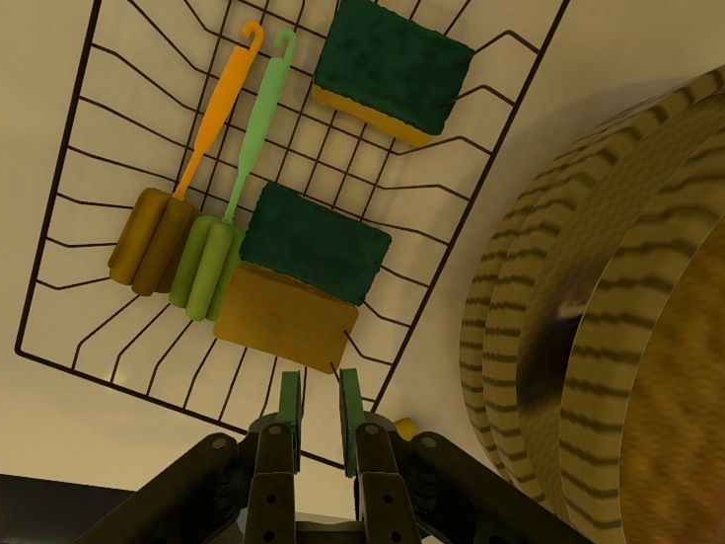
Find the depth of the spot at pixel 692,522. [inches] No need to be exact. Answer in a sentence.
The camera is 9 in from the spot at pixel 692,522.
Which one's further back, the spot at pixel 373,483 or the wire rack at pixel 87,42? Answer in a sentence.
The wire rack at pixel 87,42 sits farther back.
How far from the camera would you say the orange-yellow brush at pixel 166,218 is, in inches? No need to be exact. Tell me briefly.
Roughly 8 in from the viewpoint.
how far is the wire rack at pixel 87,42 from the orange-yellow brush at pixel 166,218 in real life
[inches] No need to be exact. Tell me briefly.
About 4 in.
how far is it the spot at pixel 369,94 to the green brush at pixel 209,258
[inches] No need to be exact. Answer in a sentence.
My estimate is 7 in.
